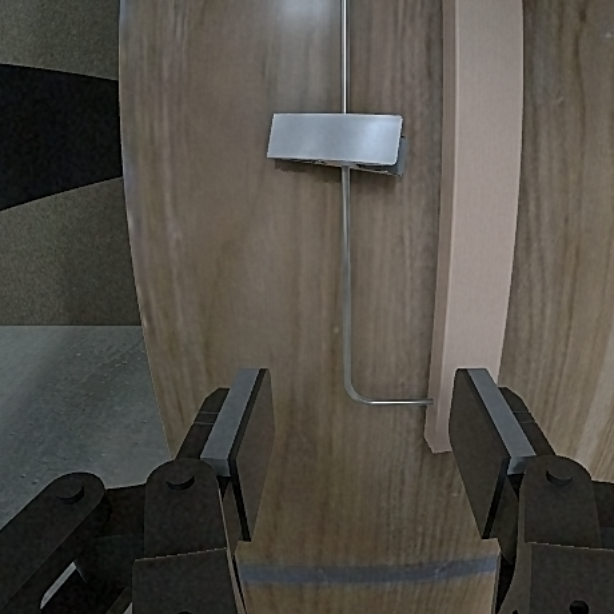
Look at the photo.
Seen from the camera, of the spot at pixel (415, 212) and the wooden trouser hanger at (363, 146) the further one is the spot at pixel (415, 212).
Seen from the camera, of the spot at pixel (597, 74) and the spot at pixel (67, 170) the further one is the spot at pixel (67, 170).
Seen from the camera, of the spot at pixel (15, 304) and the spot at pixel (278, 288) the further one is the spot at pixel (15, 304).
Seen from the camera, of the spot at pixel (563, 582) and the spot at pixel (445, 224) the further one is the spot at pixel (445, 224).
